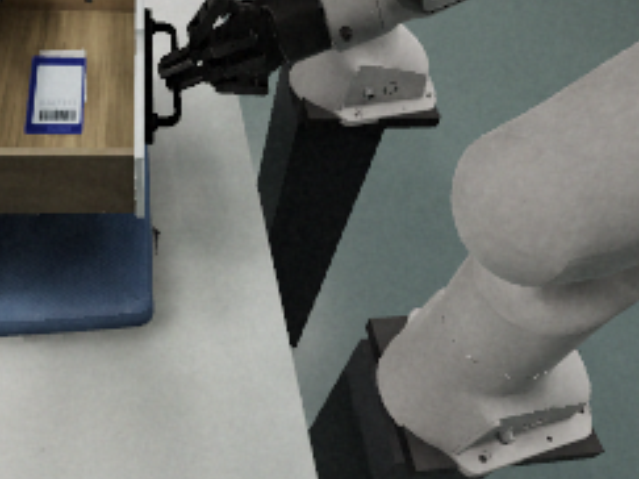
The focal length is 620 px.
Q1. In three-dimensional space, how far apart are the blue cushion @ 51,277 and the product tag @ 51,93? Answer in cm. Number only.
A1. 19.2

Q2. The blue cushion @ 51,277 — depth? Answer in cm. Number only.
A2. 62.6

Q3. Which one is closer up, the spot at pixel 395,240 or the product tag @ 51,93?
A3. product tag @ 51,93

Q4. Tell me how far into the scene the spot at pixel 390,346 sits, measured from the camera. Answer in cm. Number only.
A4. 69.0

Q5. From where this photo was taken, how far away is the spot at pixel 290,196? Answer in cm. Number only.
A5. 105.6

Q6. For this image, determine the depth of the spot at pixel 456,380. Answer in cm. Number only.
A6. 57.7

